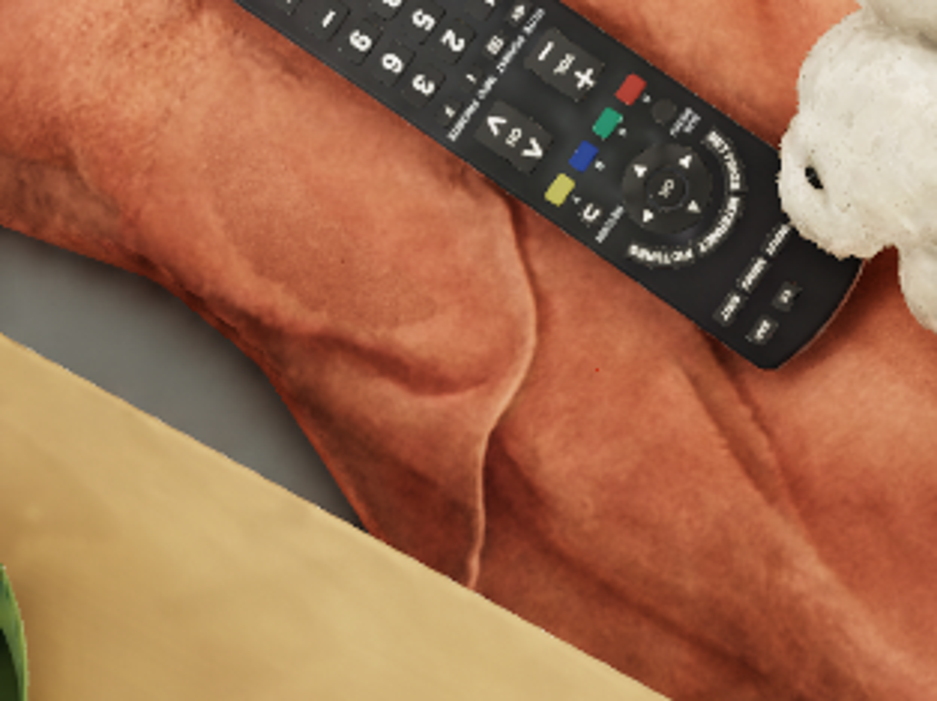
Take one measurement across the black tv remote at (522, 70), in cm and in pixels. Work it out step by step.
Actual size ≈ 4.9 cm
Edge pixels: (461, 158), (567, 6)
Apparent size = sqrt((567 - 461)^2 + (158 - 6)^2) = 185 px
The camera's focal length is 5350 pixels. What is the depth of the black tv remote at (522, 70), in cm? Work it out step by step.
Depth = focal length * actual size / apparent size = 5350 * 4.9 / 185 = 141.7 cm
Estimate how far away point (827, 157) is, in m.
1.357
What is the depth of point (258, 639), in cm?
118.1
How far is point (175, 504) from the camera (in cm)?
119.1
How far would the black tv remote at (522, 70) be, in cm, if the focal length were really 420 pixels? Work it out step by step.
Depth = focal length * actual size / apparent size = 420 * 4.9 / 185 = 11.1 cm
